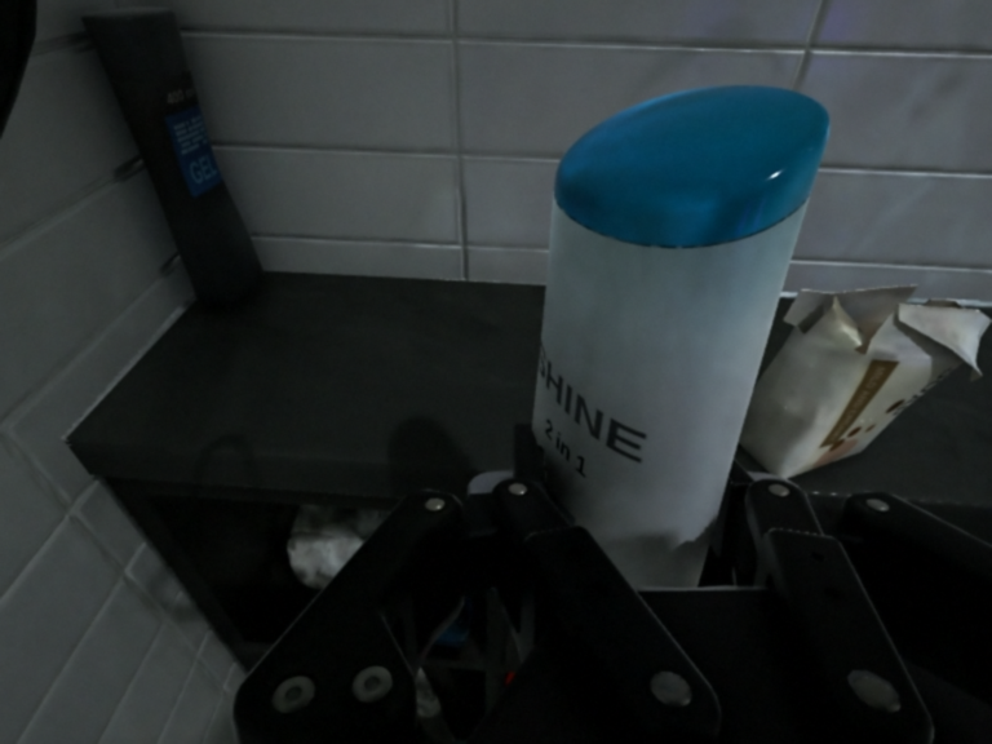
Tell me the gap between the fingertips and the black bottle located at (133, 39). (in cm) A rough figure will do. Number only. 36
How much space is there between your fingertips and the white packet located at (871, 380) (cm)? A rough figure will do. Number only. 18
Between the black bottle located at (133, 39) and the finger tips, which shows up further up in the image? the black bottle located at (133, 39)
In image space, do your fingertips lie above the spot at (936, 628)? yes
